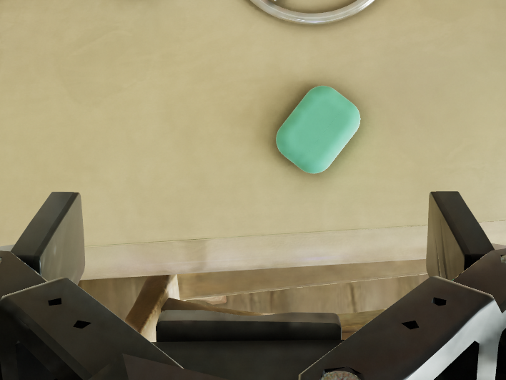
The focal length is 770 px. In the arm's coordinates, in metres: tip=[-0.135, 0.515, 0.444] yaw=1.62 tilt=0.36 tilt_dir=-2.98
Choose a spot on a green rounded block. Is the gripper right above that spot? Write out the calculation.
Green rounded block: pixel (315, 123)
Spot straight below the gripper: (288, 197)
Offset right in the image ≈ 0.020 m
Offset up in the image ≈ 0.051 m
Image right, in the arm's axes = (cos(yaw), sin(yaw)) = (cos(1.62), sin(1.62)) = (-0.049, 0.999)
Image up, in the arm's axes = (-sin(yaw), cos(yaw)) = (-0.999, -0.049)
Move = offset right × image right + offset up × image up = 0.020 × (-0.049, 0.999) + 0.051 × (-0.999, -0.049) = (-0.052, 0.017) m
Goal = tip + move = (-0.135, 0.515) + (-0.052, 0.017) = (-0.187, 0.532) m
Distance to move = √((-0.052)² + 0.017²) = 0.055 m
Lined up (within 0.02 m)? 0.055 ≥ 0.02, so no
